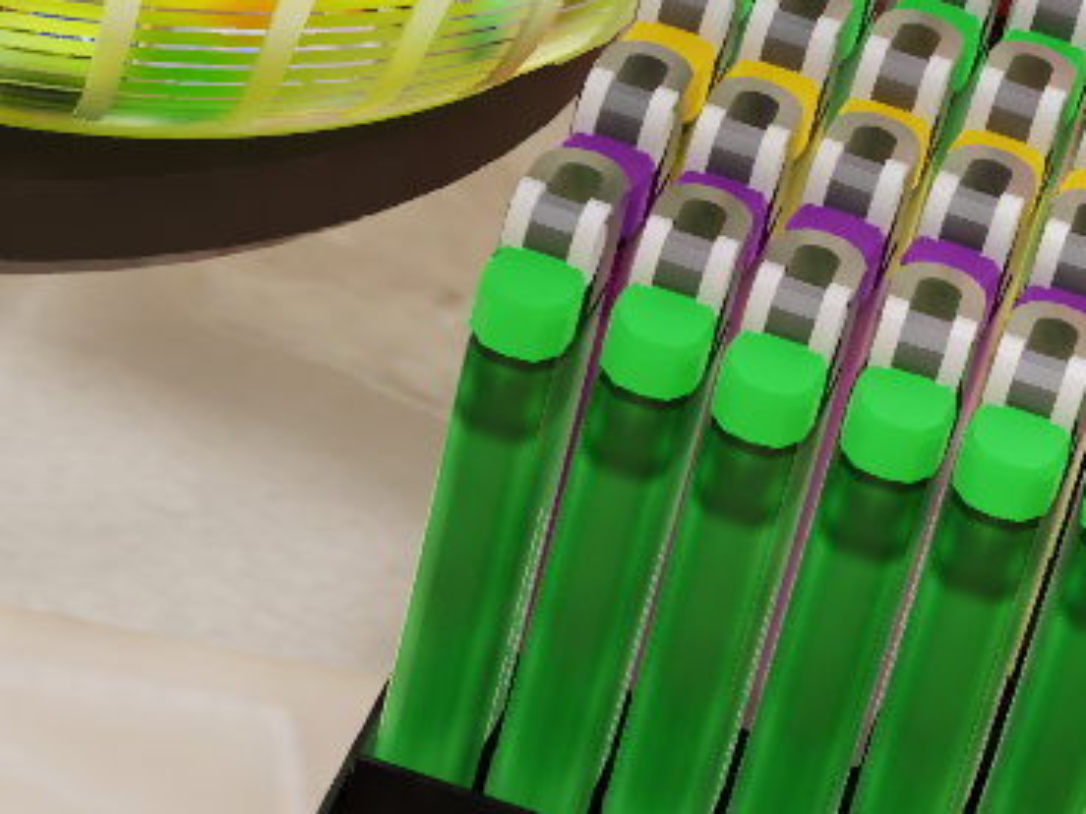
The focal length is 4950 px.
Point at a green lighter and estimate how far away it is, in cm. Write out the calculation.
Location: (842, 555)
Endpoints: (808, 530), (914, 562)
Size in pixels = sqrt((914 - 808)^2 + (562 - 530)^2) = 111 px
Actual size: about 1.1 cm
Distance = focal length * actual size / size in pixels = 4950 * 1.1 / 111 = 49.1 cm
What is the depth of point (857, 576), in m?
0.474
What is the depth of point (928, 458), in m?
0.467
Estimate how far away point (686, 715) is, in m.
0.486
